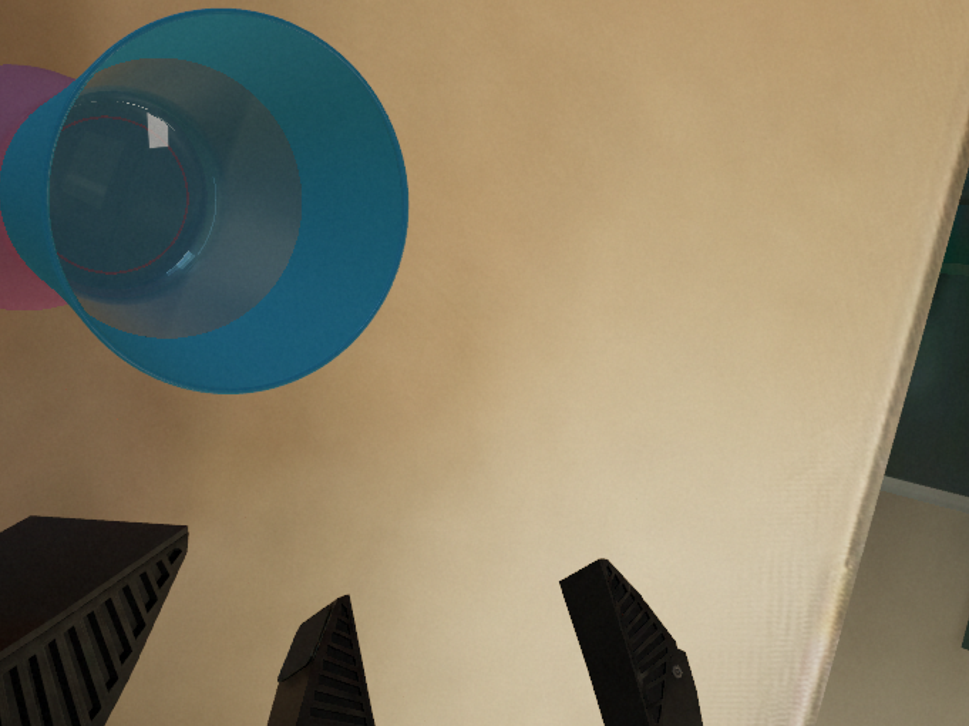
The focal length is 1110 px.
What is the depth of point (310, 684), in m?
0.33
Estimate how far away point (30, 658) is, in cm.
13.9
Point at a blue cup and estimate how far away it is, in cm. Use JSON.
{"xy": [289, 200], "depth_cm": 27.3}
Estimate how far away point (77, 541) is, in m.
0.17
